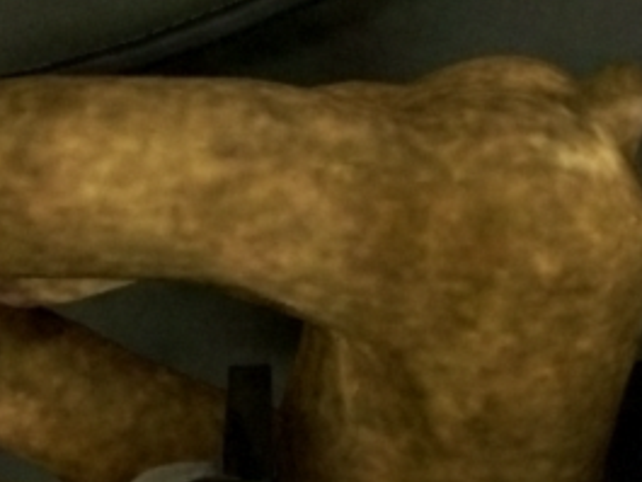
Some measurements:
Q1. From this vantage point, how far off is the spot at column 119, row 294?
A: 45 centimeters
B: 22 centimeters
A1. B

Q2. Which one's nearer, the spot at column 144, row 277 or the spot at column 415, row 85?
A: the spot at column 144, row 277
B: the spot at column 415, row 85
A2. A

Q3. Camera-to-spot at column 76, row 410 range?
A: 17 centimeters
B: 34 centimeters
C: 67 centimeters
A3. A

Q4. I'm wondering how far the spot at column 391, row 124 is from the spot at column 127, row 274.
A: 1 centimeter
B: 4 centimeters
C: 7 centimeters
D: 2 centimeters
A4. B

Q5. What's the camera's distance to the spot at column 391, row 124?
A: 9 centimeters
B: 14 centimeters
A5. B

Q6. Does the spot at column 127, row 274 sit beyond the 6 centimeters mark from the camera?
A: No
B: Yes
A6. B

Q7. Looking at this photo, what's the depth of the spot at column 568, row 158?
A: 26 centimeters
B: 4 centimeters
C: 14 centimeters
D: 7 centimeters
A7. C

